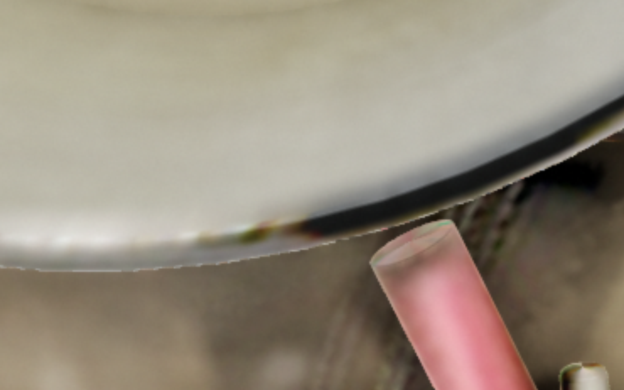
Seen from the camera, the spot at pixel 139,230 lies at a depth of 10.5 centimeters.
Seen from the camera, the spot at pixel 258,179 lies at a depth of 11.1 centimeters.
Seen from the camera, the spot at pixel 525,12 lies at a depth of 12.7 centimeters.
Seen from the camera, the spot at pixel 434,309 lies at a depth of 15.0 centimeters.
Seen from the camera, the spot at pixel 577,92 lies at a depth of 10.3 centimeters.
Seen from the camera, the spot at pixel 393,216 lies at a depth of 10.1 centimeters.
